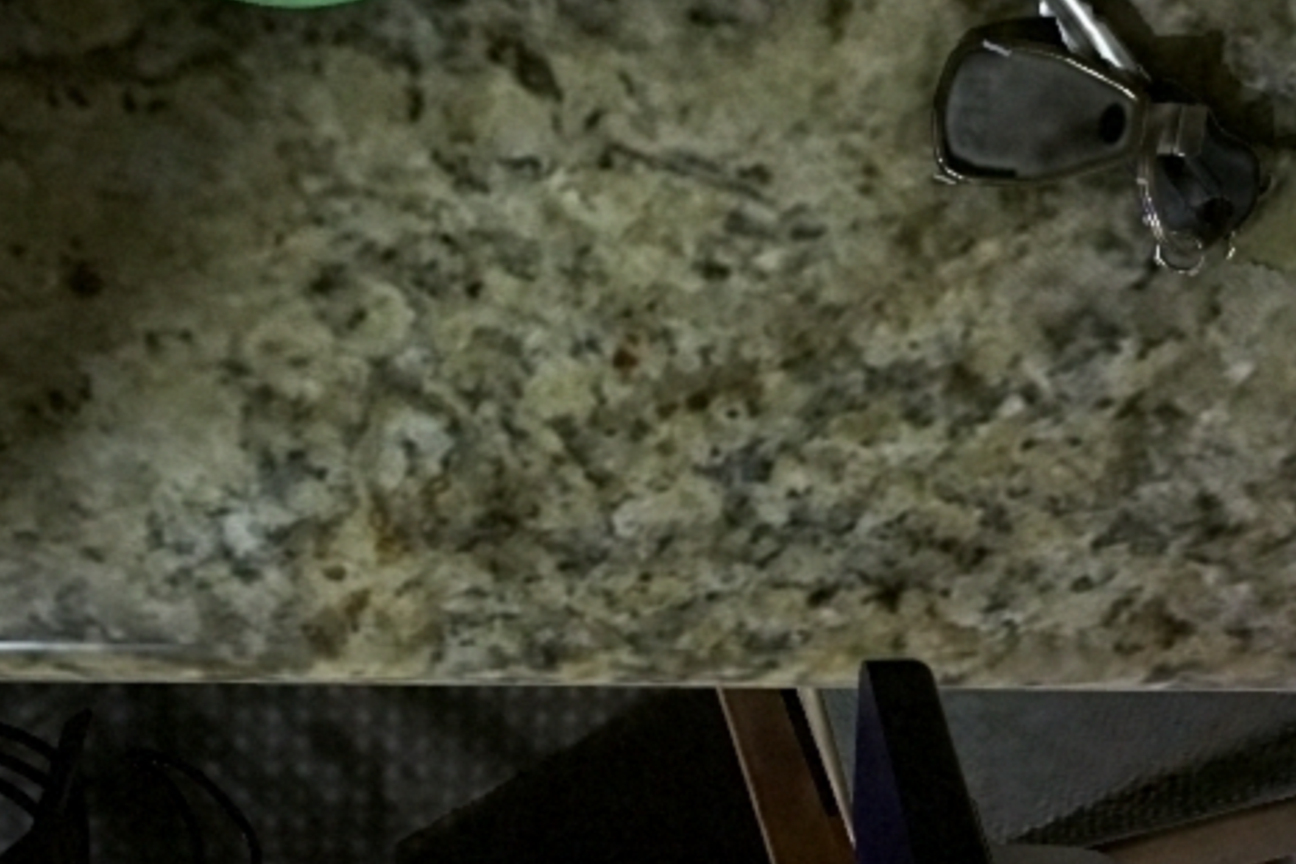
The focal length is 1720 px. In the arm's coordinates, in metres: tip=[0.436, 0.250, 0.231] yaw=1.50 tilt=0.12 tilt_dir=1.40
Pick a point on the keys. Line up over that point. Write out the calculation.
Keys: at (990, 107)
Going straight down, the gripper lands at: (418, 263)
Gap right in the image ≈ 0.099 m
Gap up in the image ≈ 0.026 m
Image right, in the arm's axes = (cos(yaw), sin(yaw)) = (cos(1.50), sin(1.50)) = (0.071, 0.997)
Image up, in the arm's axes = (-sin(yaw), cos(yaw)) = (-0.997, 0.071)
Move = gap right · image right + gap up · image up = 0.099 · (0.071, 0.997) + 0.026 · (-0.997, 0.071) = (-0.019, 0.101) m
Goal = tip + move = (0.436, 0.250) + (-0.019, 0.101) = (0.417, 0.351) m
Length of the move = √((-0.019)² + 0.101²) = 0.103 m
Lined up to begin with (within 0.02 m)? 0.103 ≥ 0.02, so no
